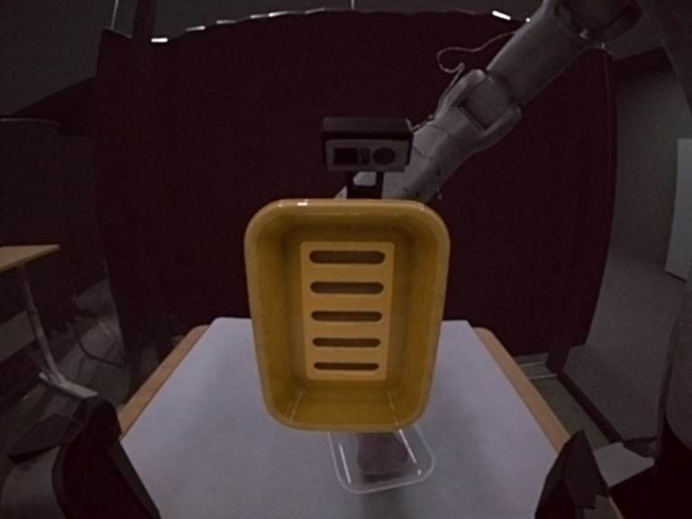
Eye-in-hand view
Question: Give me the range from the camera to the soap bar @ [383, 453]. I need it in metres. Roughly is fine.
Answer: Somewhere near 0.26 m.

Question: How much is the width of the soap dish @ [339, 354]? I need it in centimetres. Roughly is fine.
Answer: Around 9 cm across.

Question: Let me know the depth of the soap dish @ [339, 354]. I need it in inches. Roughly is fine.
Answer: Roughly 7 in from the viewpoint.

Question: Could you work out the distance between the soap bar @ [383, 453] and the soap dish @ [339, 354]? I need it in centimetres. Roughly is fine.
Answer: It's about 16 cm.

